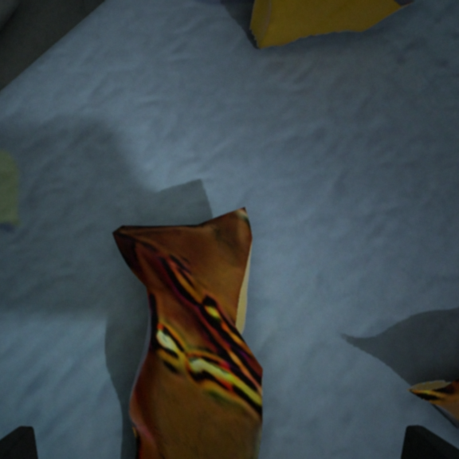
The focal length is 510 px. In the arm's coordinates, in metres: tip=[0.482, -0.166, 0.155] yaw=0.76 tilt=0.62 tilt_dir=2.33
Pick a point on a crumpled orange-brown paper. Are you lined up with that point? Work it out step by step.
Crumpled orange-brown paper: at (181, 413)
Going straight down, the gripper lands at: (210, 417)
Offset right in the picture: about -0.010 m
Offset up in the picture: about 0.001 m
Picture right, in the arm's axes = (cos(yaw), sin(yaw)) = (cos(0.76), sin(0.76)) = (0.725, 0.689)
Picture up, in the arm's axes = (-sin(yaw), cos(yaw)) = (-0.689, 0.725)
Move = offset right * picture right + offset up * picture up = -0.010 * (0.725, 0.689) + 0.001 * (-0.689, 0.725) = (-0.008, -0.006) m
Goal = tip + move = (0.482, -0.166) + (-0.008, -0.006) = (0.474, -0.172) m
Length of the move = sqrt((-0.008)^2 + (-0.006)^2) = 0.010 m
Lined up (within 0.02 m)? 0.010 < 0.02, so yes
